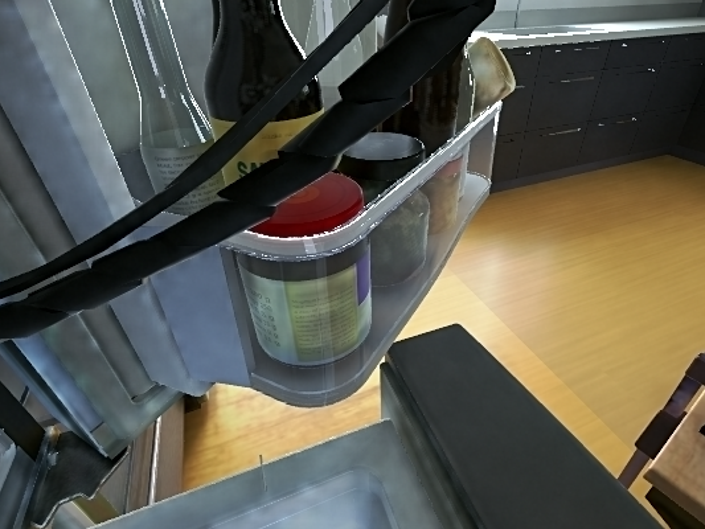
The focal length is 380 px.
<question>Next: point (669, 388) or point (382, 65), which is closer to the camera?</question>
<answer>point (382, 65)</answer>
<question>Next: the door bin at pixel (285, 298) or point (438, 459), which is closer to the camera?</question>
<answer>door bin at pixel (285, 298)</answer>
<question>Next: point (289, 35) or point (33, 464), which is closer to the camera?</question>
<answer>point (289, 35)</answer>
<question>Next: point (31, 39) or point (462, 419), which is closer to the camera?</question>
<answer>point (31, 39)</answer>
